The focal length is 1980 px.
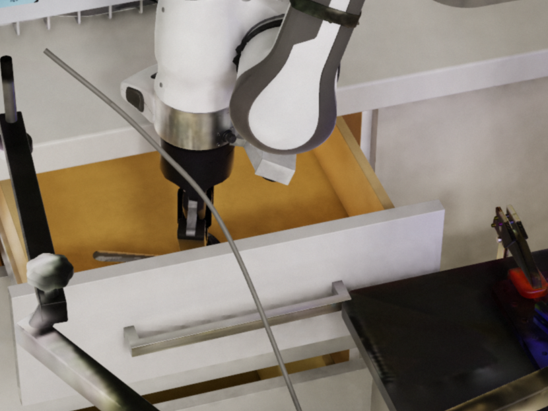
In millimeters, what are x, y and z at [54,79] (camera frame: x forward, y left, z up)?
(2134, 236, 135)

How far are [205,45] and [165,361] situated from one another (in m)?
0.360

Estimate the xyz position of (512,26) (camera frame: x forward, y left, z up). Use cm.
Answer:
(222.3, -26.8, 20.1)

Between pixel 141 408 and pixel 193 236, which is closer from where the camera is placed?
pixel 141 408

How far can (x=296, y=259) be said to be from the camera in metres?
2.020

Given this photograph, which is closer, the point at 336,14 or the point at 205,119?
the point at 336,14

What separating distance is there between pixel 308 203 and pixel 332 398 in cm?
29.9

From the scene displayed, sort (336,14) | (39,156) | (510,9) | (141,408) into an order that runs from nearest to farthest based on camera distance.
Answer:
(141,408), (336,14), (39,156), (510,9)

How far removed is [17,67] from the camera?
215.0 centimetres

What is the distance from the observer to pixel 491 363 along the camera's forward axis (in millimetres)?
1968

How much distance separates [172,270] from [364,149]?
375 mm

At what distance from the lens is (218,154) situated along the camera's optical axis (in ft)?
6.477

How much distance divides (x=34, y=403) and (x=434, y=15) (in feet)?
2.072

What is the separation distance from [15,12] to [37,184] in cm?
57.6

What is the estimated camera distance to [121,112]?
5.389 feet

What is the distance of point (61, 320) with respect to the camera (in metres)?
1.523

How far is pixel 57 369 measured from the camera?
1505 millimetres

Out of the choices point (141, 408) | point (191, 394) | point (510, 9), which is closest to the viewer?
point (141, 408)

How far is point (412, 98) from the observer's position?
7.119 ft

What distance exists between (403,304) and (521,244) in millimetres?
137

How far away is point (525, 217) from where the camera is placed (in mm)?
2386

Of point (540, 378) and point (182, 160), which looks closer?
point (540, 378)

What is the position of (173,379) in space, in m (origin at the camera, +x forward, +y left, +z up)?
(2.357, 0.119, -0.207)
